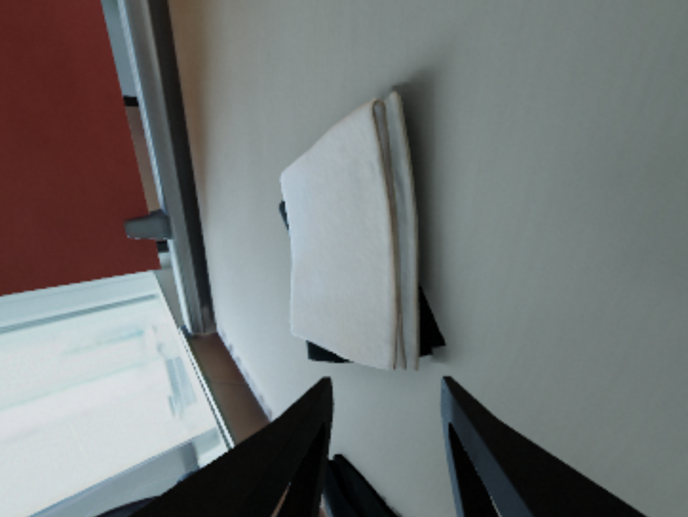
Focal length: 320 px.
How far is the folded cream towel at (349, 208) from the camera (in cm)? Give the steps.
Real size ~ 16.3 cm
Opposite edges: (344, 117), (360, 363)
Size in the image = sqrt((360 - 344)**2 + (363 - 117)**2) = 247 px
Distance from the camera = focal length * real size / size in the image = 320 * 16.3 / 247 = 21.1 cm
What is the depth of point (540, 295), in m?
0.147
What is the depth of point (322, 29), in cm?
22.3
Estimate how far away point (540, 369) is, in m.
0.155
